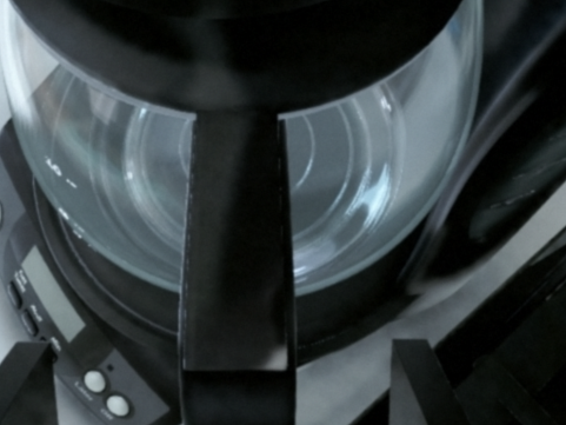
**Question:** Please give distance of the surface at 520,344 from the surface at 488,340. Report lengths in centimeters.
**Answer:** 3.4 centimeters.

**Question:** hey which is further back, the surface at 51,383 or the surface at 488,340
**Answer:** The surface at 488,340.

**Question:** In this picture, how far from the camera is the surface at 326,92? Report lengths in centimeters.
**Answer:** 12.7 centimeters.

**Question:** Is the distance from the camera to the surface at 357,382 smaller than the distance from the camera to the surface at 186,313? Yes or no?
**Answer:** No.

**Question:** Give me the range from the camera to the surface at 558,414. Report lengths in centimeters.
**Answer:** 28.8 centimeters.

**Question:** More than 10 centimeters between the camera and the surface at 520,344? Yes or no?
**Answer:** Yes.

**Question:** What distance separates the surface at 186,313 from the surface at 558,414? Report lengths in centimeters.
**Answer:** 23.6 centimeters.

